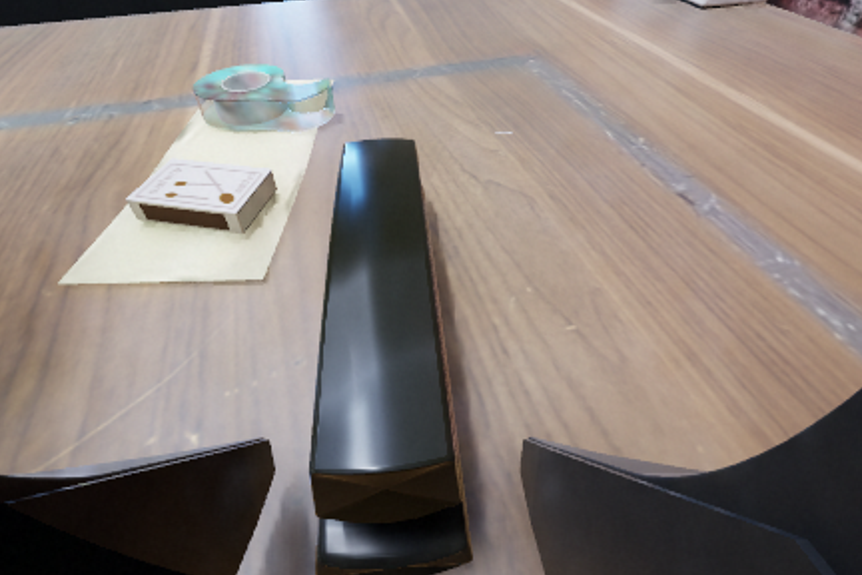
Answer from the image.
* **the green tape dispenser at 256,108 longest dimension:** 7.8 centimeters
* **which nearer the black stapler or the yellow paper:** The black stapler
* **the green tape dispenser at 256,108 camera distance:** 27.0 centimeters
